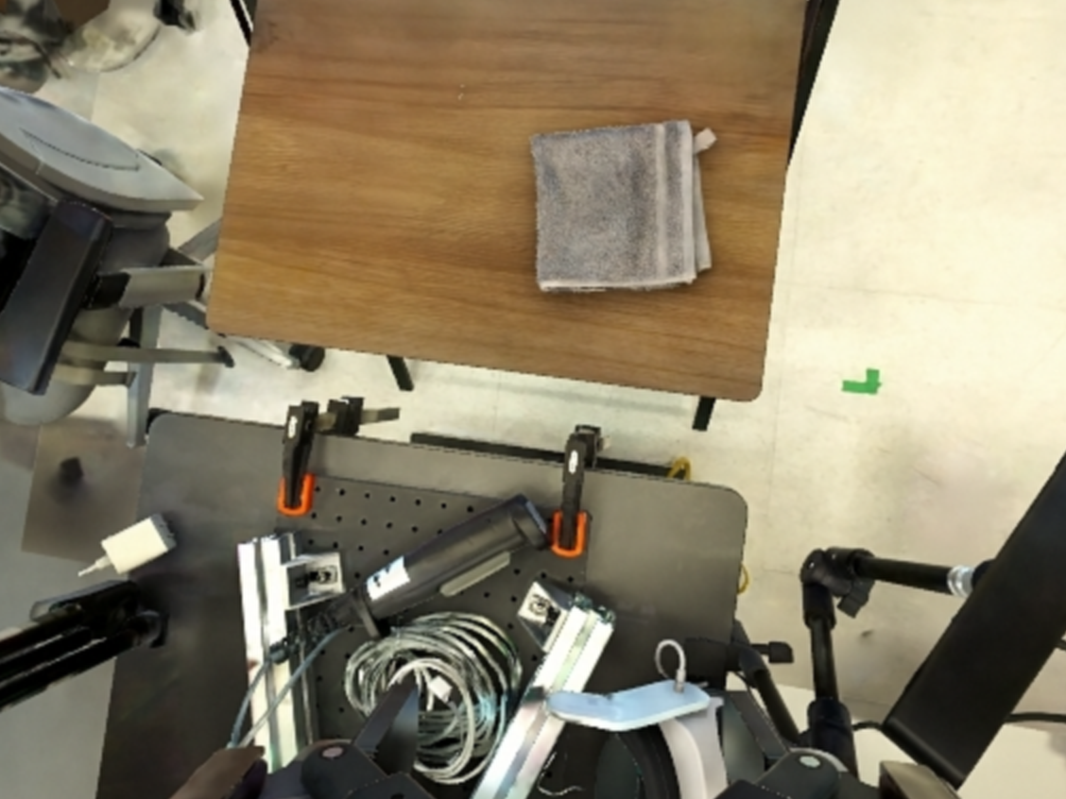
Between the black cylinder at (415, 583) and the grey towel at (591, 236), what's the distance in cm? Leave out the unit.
37.4

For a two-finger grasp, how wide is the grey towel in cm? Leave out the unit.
17.6

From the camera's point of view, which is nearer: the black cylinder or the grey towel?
black cylinder

